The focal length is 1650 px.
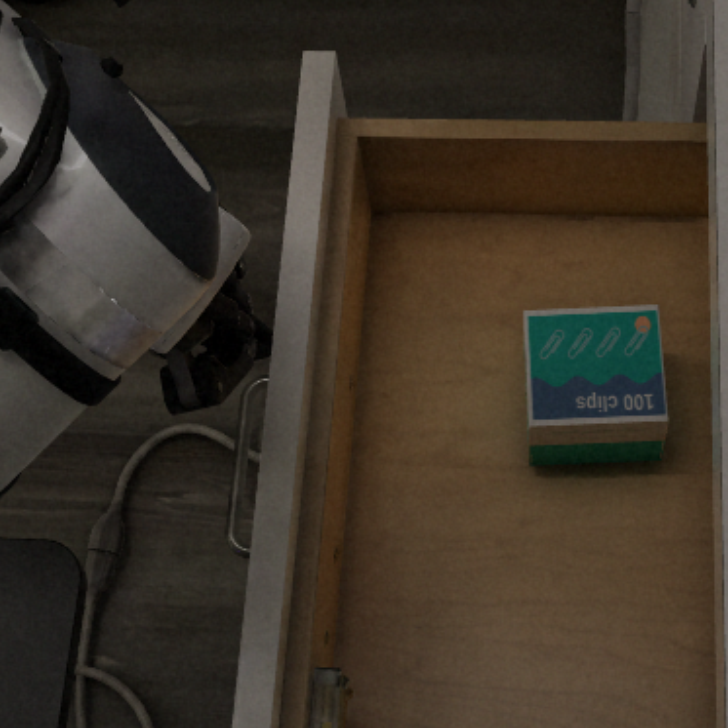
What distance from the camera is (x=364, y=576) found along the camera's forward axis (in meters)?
0.90

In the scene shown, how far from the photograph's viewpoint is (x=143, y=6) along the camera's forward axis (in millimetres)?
1983

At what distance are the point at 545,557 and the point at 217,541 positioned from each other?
826 mm

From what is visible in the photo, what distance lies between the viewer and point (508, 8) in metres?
1.93

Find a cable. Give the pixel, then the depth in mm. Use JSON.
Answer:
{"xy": [108, 551], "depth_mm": 1664}

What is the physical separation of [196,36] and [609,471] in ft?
3.88

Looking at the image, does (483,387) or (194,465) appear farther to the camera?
(194,465)

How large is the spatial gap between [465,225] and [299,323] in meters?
0.18

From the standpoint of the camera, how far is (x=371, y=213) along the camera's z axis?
1001 millimetres

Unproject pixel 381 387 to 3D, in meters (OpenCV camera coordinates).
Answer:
(0.010, 0.014, 0.951)

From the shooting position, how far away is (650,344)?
2.901 feet

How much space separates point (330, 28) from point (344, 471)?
113.1cm

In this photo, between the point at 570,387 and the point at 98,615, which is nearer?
the point at 570,387

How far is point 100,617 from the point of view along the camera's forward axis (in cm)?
165.9

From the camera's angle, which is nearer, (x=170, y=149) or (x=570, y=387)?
(x=170, y=149)

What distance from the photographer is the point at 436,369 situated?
952 mm

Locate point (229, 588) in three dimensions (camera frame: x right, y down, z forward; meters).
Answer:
(-0.135, 0.226, 1.659)

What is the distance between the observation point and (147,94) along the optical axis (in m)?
1.93
